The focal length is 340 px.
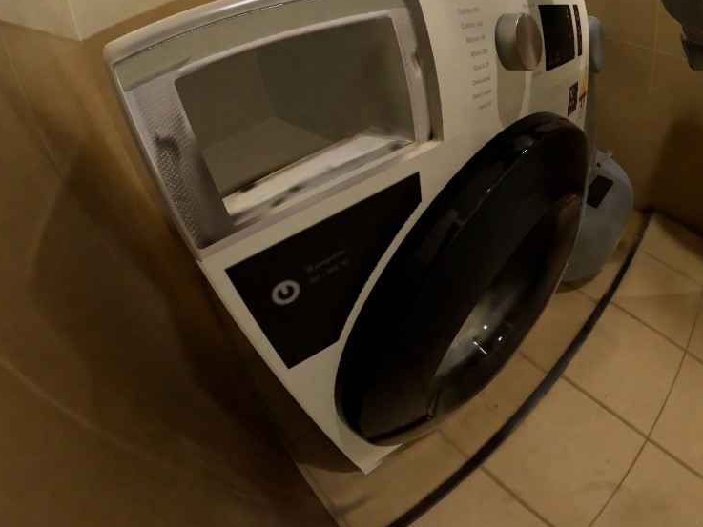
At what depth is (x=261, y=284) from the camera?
219 millimetres

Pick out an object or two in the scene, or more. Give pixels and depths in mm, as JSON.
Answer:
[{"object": "white washing machine", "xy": [320, 144], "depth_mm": 343}, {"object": "dark machine door", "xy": [452, 315], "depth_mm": 292}, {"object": "silver control knob", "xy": [515, 55], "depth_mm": 213}]

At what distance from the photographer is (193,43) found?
136mm

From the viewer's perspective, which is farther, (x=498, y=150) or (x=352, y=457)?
(x=352, y=457)

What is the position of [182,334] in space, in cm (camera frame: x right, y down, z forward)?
(-30.2, 13.5, 55.3)

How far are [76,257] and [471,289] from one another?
39.1 centimetres

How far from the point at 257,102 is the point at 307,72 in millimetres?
146

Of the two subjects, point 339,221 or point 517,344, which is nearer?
point 339,221

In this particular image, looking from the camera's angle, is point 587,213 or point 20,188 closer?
point 20,188

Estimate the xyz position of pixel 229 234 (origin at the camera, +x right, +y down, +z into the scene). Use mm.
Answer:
(-75, -16, 199)

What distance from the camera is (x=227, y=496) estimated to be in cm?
28.9

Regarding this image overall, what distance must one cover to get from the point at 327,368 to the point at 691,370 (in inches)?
38.74

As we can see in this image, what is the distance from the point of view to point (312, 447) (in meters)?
0.744

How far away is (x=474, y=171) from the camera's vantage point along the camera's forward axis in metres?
0.256

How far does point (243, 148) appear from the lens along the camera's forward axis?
0.379 m

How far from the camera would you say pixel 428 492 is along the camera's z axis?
61.9 cm

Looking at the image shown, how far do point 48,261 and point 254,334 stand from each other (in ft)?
0.640

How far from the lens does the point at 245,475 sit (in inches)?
15.12
